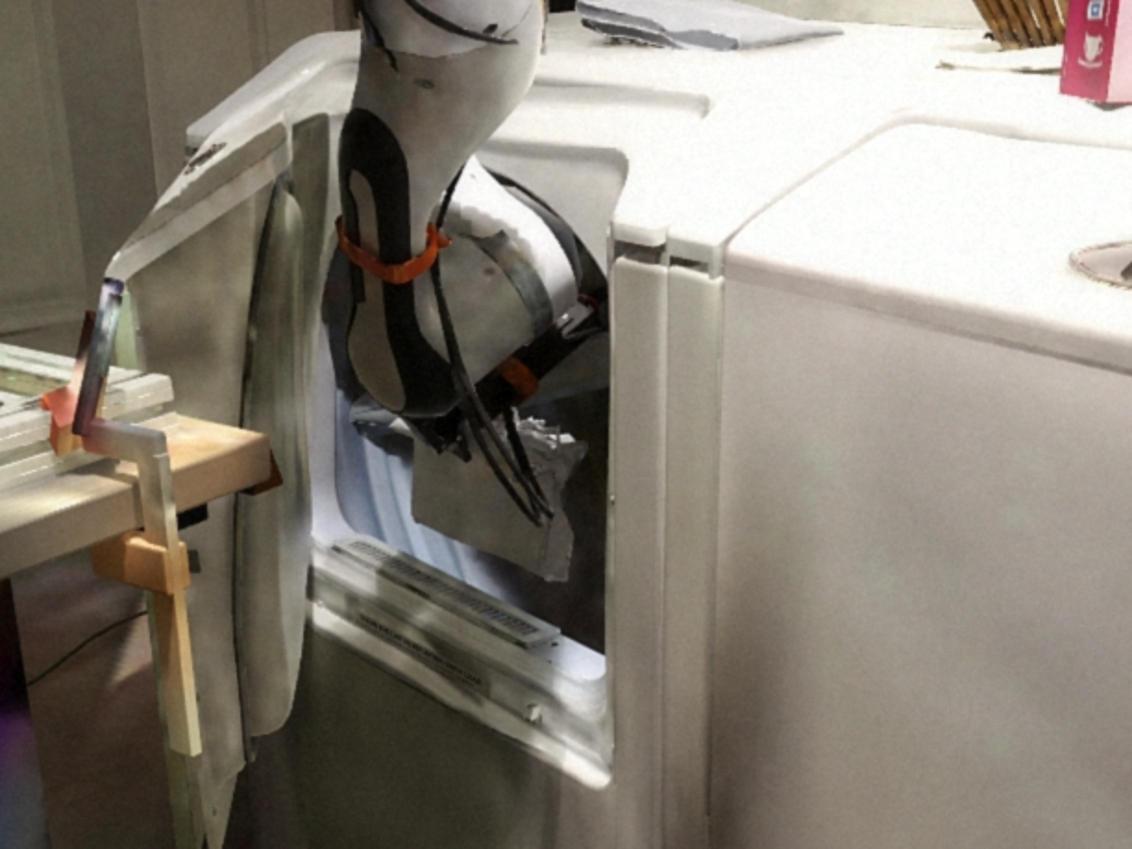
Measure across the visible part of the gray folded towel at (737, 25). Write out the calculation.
Real span ≈ 23.1 cm
Edge pixels: (581, 20), (841, 29)
Apparent span = √((841 − 581)² + (29 − 20)²) = 260 px
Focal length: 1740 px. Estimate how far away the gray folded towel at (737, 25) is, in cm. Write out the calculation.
Depth = focal length × real span / apparent span = 1740 × 23.1 / 260 = 154.6 cm
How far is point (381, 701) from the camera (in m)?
1.596
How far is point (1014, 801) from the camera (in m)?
0.979
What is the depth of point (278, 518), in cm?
122.4
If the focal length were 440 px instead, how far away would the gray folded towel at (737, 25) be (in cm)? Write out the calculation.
Depth = focal length × real span / apparent span = 440 × 23.1 / 260 = 39.1 cm
